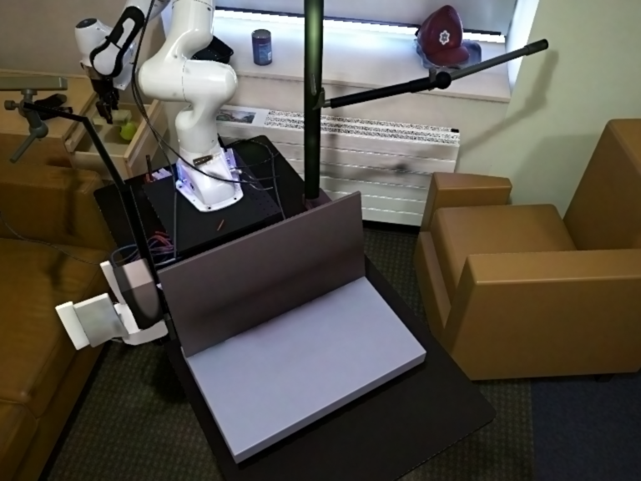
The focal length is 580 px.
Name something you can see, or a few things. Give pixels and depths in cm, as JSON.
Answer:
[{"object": "yellow sponge", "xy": [120, 119], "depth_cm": 203.5}, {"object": "laptop", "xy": [276, 312], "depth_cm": 136.0}, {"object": "blue can", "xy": [264, 36], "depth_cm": 219.6}, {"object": "sticker", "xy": [249, 117], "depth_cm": 231.4}, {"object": "dark red cap", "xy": [434, 37], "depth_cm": 222.6}]

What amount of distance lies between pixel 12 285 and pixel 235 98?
1.07 meters

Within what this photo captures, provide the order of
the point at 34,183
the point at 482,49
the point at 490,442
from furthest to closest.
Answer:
the point at 482,49 > the point at 490,442 > the point at 34,183

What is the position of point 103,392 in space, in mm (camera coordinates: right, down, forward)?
(-806, 565, 2160)

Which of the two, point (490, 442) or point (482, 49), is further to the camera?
point (482, 49)

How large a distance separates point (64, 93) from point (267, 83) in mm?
763

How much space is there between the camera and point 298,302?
138.0 centimetres

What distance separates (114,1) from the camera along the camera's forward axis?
2127 millimetres

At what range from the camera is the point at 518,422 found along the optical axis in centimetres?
210.9

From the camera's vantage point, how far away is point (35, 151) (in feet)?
6.77

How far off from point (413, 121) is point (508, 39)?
1.723ft

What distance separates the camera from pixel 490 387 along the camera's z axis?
2.20 metres

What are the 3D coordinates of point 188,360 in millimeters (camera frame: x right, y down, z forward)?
(-293, 265, 1289)

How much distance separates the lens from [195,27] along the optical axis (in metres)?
1.48

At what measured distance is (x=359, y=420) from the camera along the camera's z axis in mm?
1313

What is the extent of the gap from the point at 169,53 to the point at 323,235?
24.68 inches

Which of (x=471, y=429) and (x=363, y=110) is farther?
(x=363, y=110)

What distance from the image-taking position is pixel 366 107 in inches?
89.48
